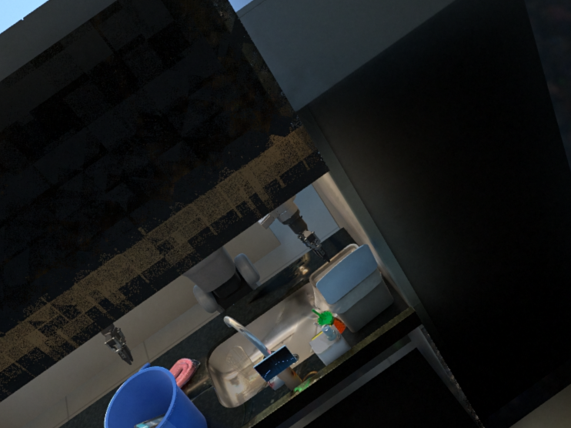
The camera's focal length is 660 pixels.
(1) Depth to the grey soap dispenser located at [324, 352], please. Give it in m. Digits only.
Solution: 2.11
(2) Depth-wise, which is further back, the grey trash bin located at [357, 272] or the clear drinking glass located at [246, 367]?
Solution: clear drinking glass
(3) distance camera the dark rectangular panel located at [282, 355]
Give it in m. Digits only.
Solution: 2.02
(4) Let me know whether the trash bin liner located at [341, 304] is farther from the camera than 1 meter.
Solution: Yes.
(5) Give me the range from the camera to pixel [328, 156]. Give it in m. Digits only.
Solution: 1.80
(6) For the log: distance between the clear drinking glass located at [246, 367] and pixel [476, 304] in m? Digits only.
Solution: 0.89
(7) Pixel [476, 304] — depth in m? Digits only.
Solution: 2.36
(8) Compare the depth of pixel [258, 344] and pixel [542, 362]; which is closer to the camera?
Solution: pixel [258, 344]
